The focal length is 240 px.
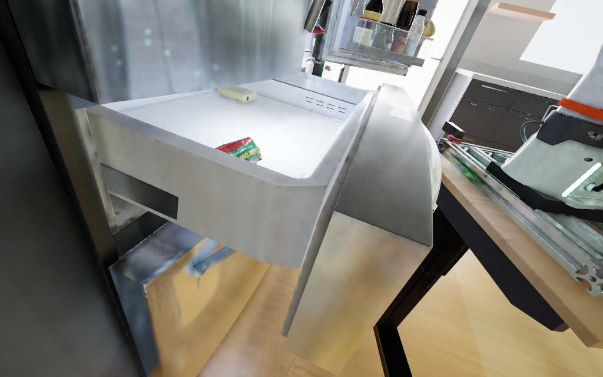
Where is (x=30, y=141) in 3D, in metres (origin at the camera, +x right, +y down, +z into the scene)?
(-0.283, -0.050, 0.254)

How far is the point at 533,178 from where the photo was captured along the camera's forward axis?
48.9 cm

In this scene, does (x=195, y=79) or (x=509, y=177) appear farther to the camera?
(x=509, y=177)

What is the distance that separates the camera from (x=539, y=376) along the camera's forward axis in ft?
3.184

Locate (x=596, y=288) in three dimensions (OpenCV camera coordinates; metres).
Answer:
(0.427, 0.146, 0.351)

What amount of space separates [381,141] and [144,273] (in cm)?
40.5

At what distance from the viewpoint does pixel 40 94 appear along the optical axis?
23.7cm

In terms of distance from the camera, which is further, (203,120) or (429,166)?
(203,120)

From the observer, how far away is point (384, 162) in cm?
28.4

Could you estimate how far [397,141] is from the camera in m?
0.360

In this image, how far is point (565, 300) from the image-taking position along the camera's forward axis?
33.8 centimetres

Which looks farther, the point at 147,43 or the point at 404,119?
the point at 404,119

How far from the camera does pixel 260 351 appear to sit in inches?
33.18

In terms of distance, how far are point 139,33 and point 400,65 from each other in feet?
3.436

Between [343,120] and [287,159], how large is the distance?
0.465 meters

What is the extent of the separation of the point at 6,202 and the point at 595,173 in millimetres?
870

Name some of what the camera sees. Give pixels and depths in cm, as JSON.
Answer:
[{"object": "pale yellow box", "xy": [239, 93], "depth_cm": 84.3}]

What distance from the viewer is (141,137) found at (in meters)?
0.288
